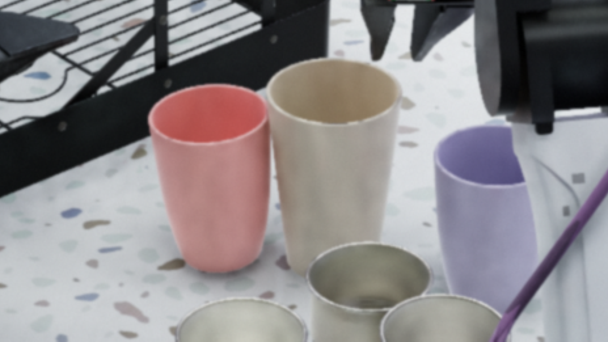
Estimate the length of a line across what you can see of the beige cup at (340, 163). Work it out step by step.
Physical size ≈ 7.7 cm
Opposite edges: (275, 172), (392, 157)
Size in pixels = √((392 − 275)² + (172 − 157)²) = 118 px
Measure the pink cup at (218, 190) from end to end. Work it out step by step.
Physical size ≈ 12.3 cm
Opposite edges: (203, 85), (230, 271)
Size in pixels = √((230 − 203)² + (271 − 85)²) = 188 px
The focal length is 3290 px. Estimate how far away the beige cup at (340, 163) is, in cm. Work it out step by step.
Depth = focal length × physical size ÷ size in pixels = 3290 × 7.7 ÷ 118 = 214.7 cm
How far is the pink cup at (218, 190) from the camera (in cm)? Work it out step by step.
Depth = focal length × physical size ÷ size in pixels = 3290 × 12.3 ÷ 188 = 215.2 cm
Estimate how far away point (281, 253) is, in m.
2.174
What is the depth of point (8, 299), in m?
2.119
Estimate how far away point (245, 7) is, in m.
2.426
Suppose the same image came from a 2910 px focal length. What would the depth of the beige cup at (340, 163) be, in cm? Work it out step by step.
Depth = focal length × physical size ÷ size in pixels = 2910 × 7.7 ÷ 118 = 189.9 cm
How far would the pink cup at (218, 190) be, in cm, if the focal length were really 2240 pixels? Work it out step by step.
Depth = focal length × physical size ÷ size in pixels = 2240 × 12.3 ÷ 188 = 146.6 cm
